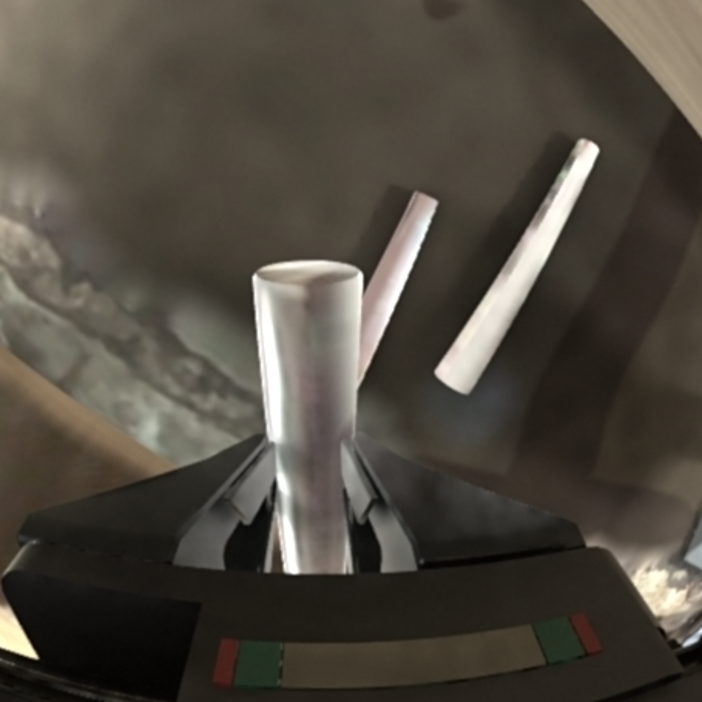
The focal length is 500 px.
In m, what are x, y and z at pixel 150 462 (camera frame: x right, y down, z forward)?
(-0.124, 0.073, 0.293)

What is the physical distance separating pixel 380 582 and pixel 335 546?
0.085 metres

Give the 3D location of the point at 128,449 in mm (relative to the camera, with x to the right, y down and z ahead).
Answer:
(-136, 66, 288)

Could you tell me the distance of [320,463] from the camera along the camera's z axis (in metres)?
0.113

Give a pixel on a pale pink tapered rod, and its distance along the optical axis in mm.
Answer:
(395,266), 253 mm

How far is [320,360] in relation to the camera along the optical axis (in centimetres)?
10.2

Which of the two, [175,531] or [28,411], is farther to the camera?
[28,411]

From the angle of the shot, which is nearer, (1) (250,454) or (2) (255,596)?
(2) (255,596)

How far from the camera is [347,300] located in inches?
3.96

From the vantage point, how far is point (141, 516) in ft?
0.189

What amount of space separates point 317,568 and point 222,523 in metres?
0.065

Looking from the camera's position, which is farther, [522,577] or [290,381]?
[290,381]

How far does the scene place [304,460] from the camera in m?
0.112

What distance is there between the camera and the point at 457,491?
2.84 inches

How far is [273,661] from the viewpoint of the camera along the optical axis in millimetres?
37

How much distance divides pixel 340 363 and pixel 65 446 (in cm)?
22.5

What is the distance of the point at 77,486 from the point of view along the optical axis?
9.39 inches
